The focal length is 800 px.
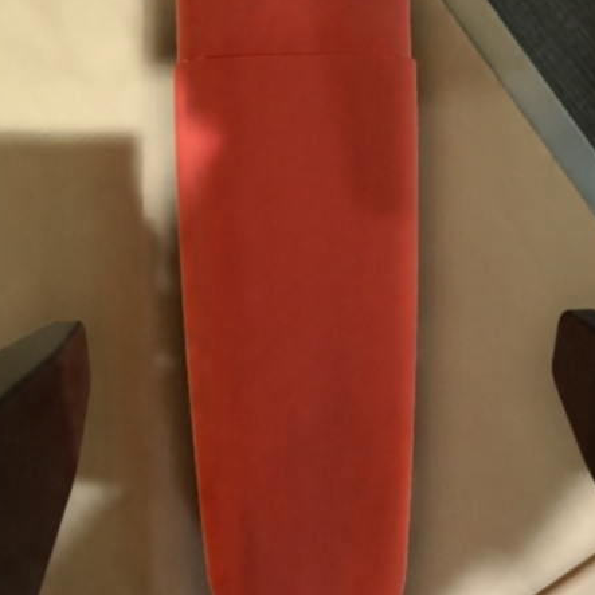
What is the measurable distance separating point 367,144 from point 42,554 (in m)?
0.081

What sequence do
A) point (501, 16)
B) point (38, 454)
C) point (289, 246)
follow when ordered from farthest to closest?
point (501, 16) → point (289, 246) → point (38, 454)

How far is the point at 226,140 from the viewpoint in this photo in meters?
0.132

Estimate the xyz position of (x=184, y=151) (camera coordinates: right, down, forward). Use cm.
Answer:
(-1.9, -2.5, 13.4)

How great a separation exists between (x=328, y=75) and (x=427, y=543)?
0.087 metres

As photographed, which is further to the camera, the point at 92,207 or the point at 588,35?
the point at 588,35

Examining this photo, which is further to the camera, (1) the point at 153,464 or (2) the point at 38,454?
(1) the point at 153,464

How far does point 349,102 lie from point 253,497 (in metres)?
0.067

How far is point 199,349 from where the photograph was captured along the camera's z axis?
0.435ft

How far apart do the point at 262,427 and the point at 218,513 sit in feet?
0.053

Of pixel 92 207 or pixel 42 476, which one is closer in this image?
pixel 42 476

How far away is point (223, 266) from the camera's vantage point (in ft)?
0.432

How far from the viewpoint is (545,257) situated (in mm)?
154

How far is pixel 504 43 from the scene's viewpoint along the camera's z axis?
0.157m

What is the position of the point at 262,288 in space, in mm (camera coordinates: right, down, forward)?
(-6, -2, 131)

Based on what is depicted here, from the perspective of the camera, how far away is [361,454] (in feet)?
0.434

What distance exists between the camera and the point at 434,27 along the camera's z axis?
0.154 m

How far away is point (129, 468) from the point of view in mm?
150

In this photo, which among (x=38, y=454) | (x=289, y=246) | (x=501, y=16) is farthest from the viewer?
(x=501, y=16)

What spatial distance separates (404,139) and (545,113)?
0.125ft

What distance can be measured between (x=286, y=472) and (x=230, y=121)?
59 mm

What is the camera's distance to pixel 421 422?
0.501 feet

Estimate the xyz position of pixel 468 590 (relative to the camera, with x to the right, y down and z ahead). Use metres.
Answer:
(0.032, 0.055, 0.153)
